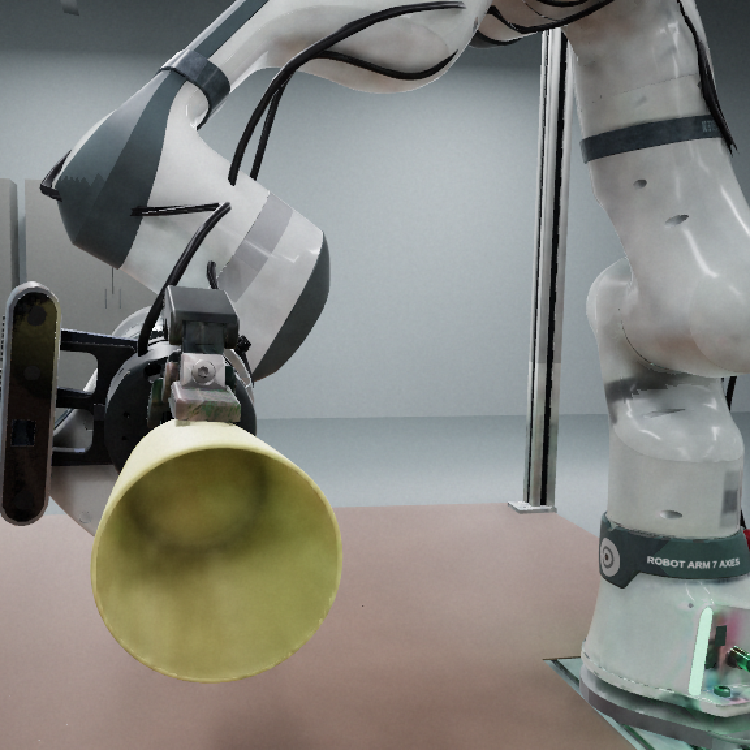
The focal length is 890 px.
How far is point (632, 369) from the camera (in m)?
0.815
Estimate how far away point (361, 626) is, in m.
1.000
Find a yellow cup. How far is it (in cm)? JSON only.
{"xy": [202, 550], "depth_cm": 35.1}
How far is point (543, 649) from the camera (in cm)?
94.3
